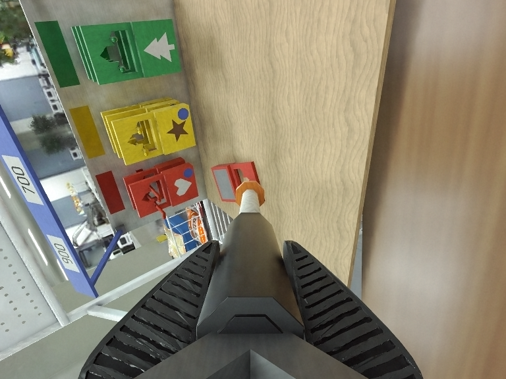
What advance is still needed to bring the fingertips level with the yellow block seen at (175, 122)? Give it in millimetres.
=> 310 mm
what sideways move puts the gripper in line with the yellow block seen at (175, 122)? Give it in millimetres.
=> left by 113 mm
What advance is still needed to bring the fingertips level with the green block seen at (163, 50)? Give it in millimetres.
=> 337 mm
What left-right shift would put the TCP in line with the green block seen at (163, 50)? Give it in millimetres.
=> left by 118 mm
